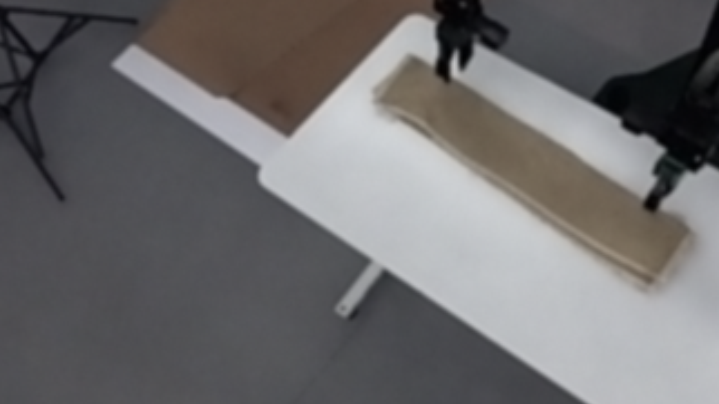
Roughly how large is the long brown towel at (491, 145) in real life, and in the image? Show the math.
Real span ≈ 77.9 cm
Edge pixels: (386, 77), (676, 265)
Span in pixels = √((676 - 386)² + (265 - 77)²) = 346 px
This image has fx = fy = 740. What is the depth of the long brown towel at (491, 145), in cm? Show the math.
Depth = focal length · real span / span in pixels = 740 · 77.9 / 346 = 166.6 cm
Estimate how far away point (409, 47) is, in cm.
179.7
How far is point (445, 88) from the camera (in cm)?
171.3
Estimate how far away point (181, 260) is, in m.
2.465
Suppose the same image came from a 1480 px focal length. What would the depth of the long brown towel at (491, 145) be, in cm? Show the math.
Depth = focal length · real span / span in pixels = 1480 · 77.9 / 346 = 333.2 cm
